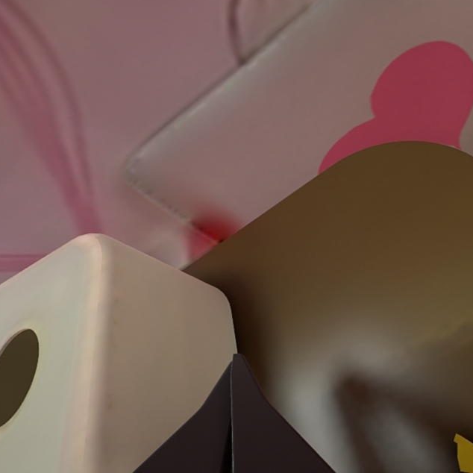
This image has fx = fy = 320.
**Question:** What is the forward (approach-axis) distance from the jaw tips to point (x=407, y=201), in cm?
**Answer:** 6.8 centimeters

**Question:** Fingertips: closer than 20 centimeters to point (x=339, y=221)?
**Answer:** yes

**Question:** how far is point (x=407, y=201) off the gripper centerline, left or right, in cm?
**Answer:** right: 8.2 centimeters

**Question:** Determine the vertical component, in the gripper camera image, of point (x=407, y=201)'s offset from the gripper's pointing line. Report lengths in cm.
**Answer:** up: 4.3 centimeters

